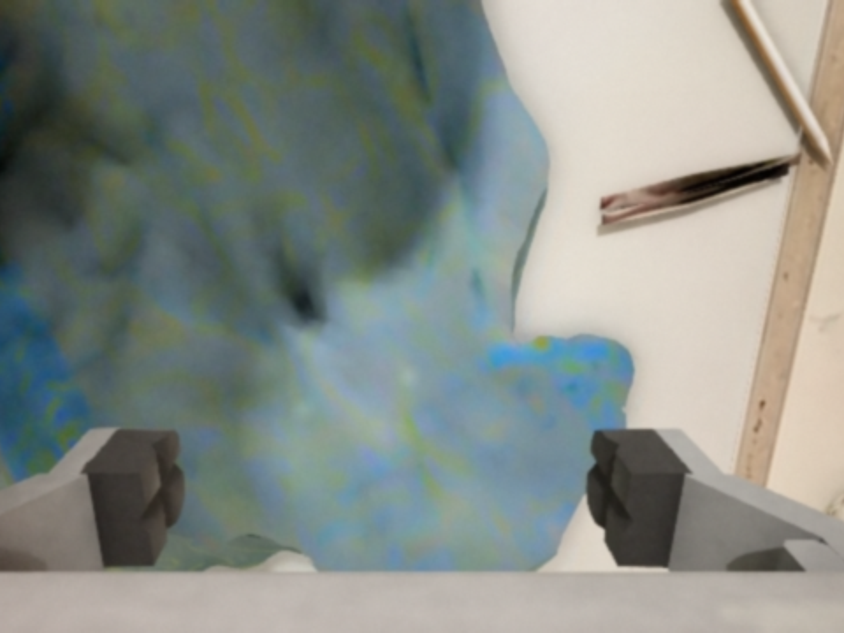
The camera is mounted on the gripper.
(1) Before grasping the point at (36, 419), does the gripper need to go left?
Solution: yes
(2) Before grasping the tweezers, does the gripper need to go left?
Solution: no
(3) Before grasping the wooden stick, does the gripper need to go left?
Solution: no
(4) Before grasping the point at (192, 480), does the gripper need to go left?
Solution: yes
(5) What depth does the camera see the wooden stick at in centimeters?
Solution: 25.1 cm
